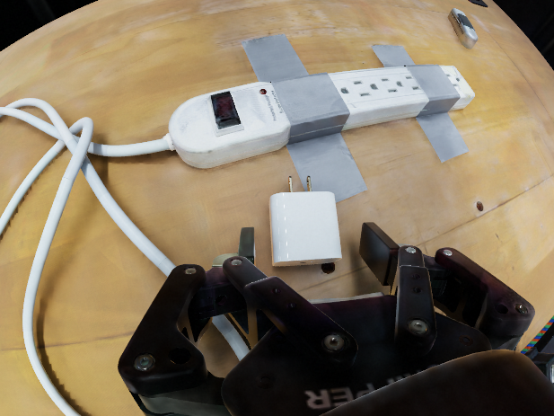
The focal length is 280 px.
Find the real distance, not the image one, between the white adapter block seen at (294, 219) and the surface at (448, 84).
About 209 millimeters.

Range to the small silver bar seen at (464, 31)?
That's 277 millimeters.

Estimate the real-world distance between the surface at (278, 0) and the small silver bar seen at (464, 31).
Roughly 265 millimeters in a straight line.

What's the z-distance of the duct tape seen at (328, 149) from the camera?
The duct tape seen at (328, 149) sits about 210 millimeters away.

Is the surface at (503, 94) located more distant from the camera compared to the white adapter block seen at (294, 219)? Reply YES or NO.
YES.

